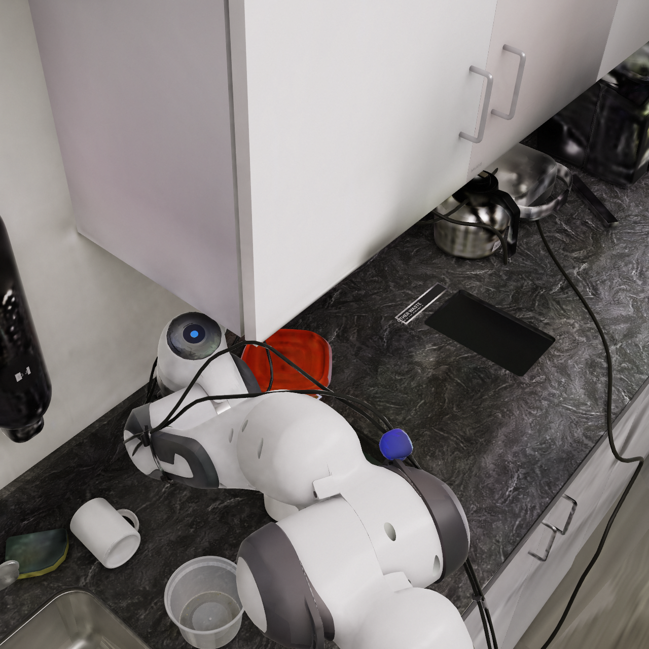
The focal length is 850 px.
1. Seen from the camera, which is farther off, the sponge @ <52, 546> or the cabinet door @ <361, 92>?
the sponge
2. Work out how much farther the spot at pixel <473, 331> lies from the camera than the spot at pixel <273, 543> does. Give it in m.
about 1.29 metres
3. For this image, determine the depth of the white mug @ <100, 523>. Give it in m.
about 1.26 metres
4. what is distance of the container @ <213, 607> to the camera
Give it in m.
about 1.24 metres
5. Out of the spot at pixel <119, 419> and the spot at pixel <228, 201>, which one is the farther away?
the spot at pixel <119, 419>
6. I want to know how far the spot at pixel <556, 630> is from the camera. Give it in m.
about 1.68 metres
